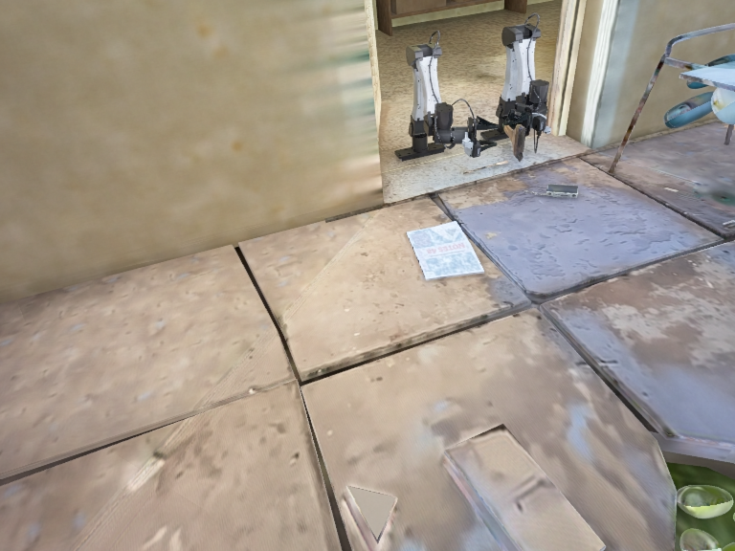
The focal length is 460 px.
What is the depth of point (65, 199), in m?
1.264
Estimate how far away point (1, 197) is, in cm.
121.3
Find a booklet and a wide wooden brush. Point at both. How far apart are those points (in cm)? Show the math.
Booklet: pixel (447, 244), depth ≈ 135.8 cm
Wide wooden brush: pixel (517, 135), depth ≈ 143.8 cm
Gap in the image plane ≈ 41.8 cm
Depth gap = 143.8 - 135.8 = 8.0 cm
Total distance = sqrt(gap in the image plane^2 + depth gap^2) = sqrt(41.8^2 + 8.0^2) = 42.6 cm
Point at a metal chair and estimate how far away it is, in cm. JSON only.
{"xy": [718, 77], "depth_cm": 116.7}
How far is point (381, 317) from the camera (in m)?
1.155
